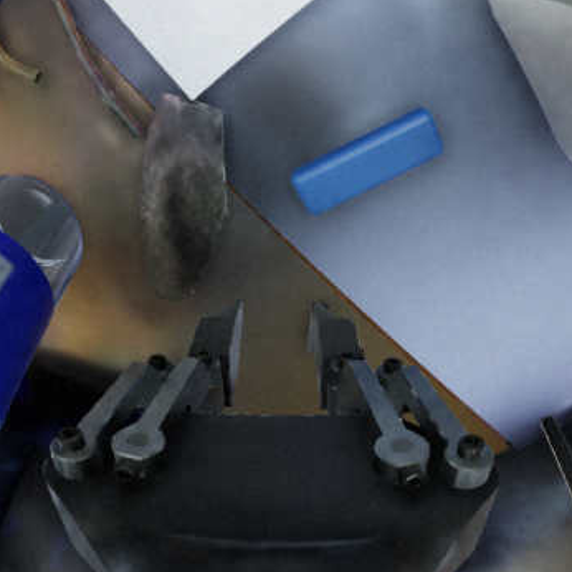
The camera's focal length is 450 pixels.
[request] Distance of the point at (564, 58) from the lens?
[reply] Roughly 108 millimeters
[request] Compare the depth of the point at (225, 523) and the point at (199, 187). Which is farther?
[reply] The point at (199, 187)
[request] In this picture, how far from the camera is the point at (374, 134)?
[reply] Roughly 179 millimeters
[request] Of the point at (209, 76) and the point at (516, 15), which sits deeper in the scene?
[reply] The point at (209, 76)
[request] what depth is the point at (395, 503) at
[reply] Roughly 79 millimeters
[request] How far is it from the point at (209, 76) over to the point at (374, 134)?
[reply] Roughly 73 millimeters
